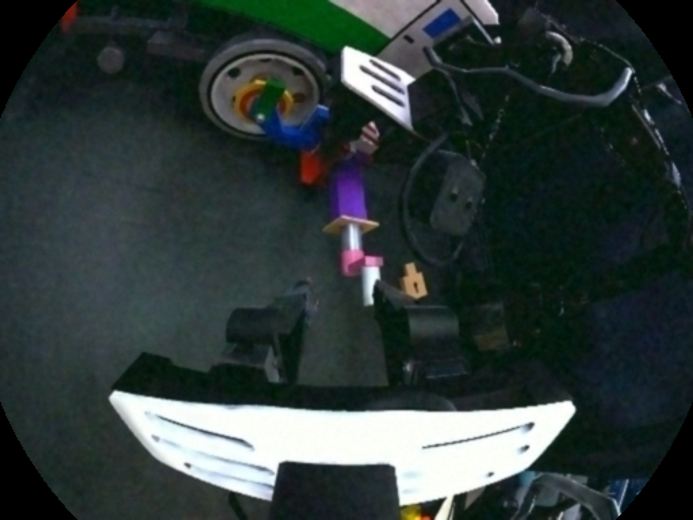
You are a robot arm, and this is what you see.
Query: i need the depth for the housing located at (x=349, y=190)
Result: 23.4 cm
Query: Which is the far one, point (x=240, y=255) or point (x=559, y=237)?
Result: point (x=559, y=237)
Query: What's the depth to point (x=596, y=329)?
Result: 37.6 cm
Query: is point (x=460, y=229) further away than 9 cm from cam
Result: yes
Query: What's the z-distance of point (x=61, y=228) from the camera?
Result: 13.2 cm
Query: What's the distance to point (x=601, y=266) from the camera position?
Result: 40.5 cm
